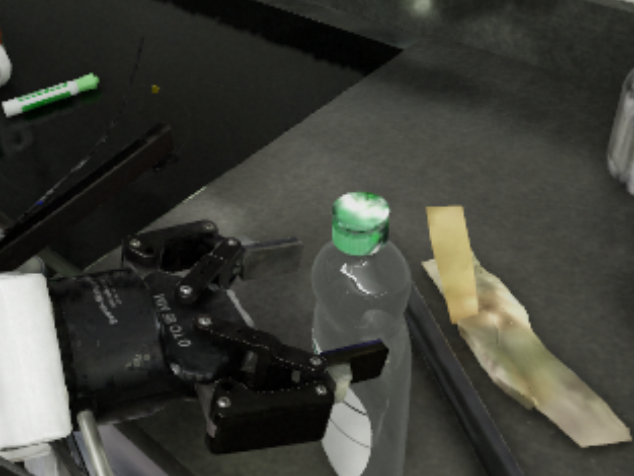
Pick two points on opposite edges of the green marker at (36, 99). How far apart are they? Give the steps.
Real span ≈ 9.3 cm
Edges: (4, 110), (76, 86)
Span in pixels = sqrt((76 - 4)^2 + (110 - 86)^2) = 76 px
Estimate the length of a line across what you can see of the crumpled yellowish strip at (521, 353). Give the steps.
Real span ≈ 18.9 cm
Edges: (429, 231), (591, 445)
Span in pixels = sqrt((591 - 429)^2 + (445 - 231)^2) = 268 px
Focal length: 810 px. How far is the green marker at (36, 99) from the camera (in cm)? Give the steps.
Distance = focal length * real span / span in pixels = 810 * 9.3 / 76 = 99.1 cm
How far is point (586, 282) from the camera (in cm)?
69.0
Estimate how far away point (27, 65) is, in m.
1.095
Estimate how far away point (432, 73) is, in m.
0.961
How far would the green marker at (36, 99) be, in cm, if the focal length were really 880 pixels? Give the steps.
Distance = focal length * real span / span in pixels = 880 * 9.3 / 76 = 107.7 cm
